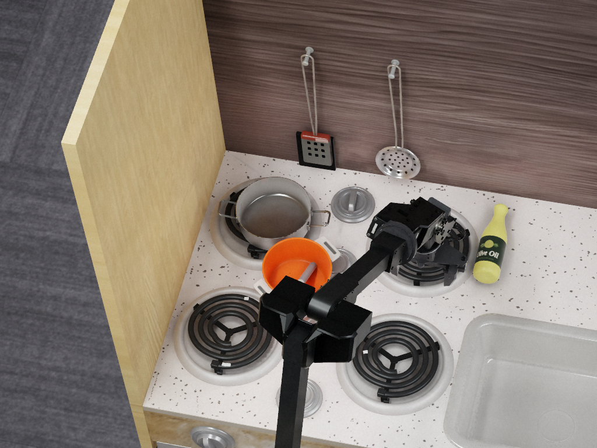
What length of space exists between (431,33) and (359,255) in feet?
1.073

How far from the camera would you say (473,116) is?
2.560 metres

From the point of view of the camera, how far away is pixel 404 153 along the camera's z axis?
8.676 feet

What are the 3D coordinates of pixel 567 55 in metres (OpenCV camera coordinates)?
(0.306, -0.192, 2.424)

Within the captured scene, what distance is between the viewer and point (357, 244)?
104.21 inches

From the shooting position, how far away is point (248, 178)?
271.6cm

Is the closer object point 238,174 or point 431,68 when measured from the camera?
point 431,68

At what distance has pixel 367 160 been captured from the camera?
2.686 meters

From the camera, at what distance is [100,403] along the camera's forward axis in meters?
3.238

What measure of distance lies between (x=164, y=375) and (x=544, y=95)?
56.1cm

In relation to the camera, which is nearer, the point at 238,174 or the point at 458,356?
the point at 458,356

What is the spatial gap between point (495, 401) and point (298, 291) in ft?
1.653

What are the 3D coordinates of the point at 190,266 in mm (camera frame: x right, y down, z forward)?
(-133, 52, 2645)

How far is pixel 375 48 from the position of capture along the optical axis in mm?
2498

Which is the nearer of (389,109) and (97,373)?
(389,109)

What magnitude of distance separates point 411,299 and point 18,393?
886mm

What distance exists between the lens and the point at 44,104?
11.736 feet
